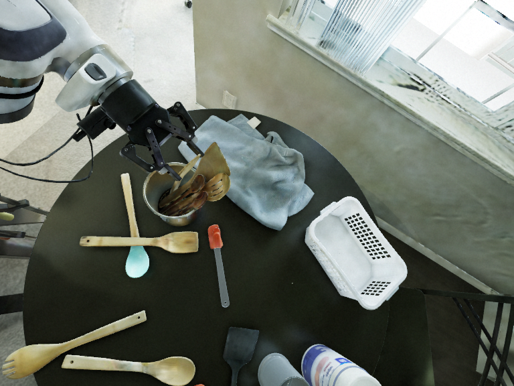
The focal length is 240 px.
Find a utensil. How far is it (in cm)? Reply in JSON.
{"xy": [216, 240], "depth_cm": 70.8}
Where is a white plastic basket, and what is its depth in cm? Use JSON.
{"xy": [355, 279], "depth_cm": 77.6}
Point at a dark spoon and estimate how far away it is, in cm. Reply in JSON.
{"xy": [199, 204], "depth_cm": 56.6}
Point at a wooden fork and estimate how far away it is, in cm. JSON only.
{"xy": [25, 358], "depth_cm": 54.2}
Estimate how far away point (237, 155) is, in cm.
80.2
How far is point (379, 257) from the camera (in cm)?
82.2
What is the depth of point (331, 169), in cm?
88.8
